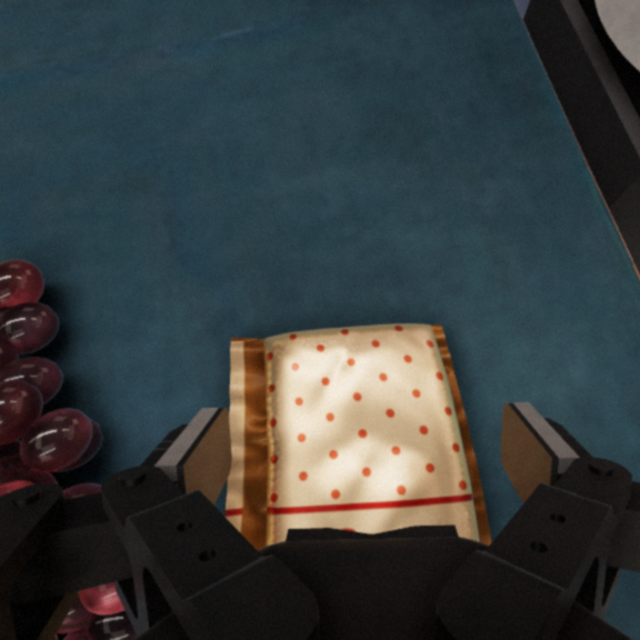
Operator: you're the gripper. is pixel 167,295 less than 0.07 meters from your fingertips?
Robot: No.
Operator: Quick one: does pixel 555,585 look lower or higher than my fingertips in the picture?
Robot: Lower.
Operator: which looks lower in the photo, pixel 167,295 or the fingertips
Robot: The fingertips.
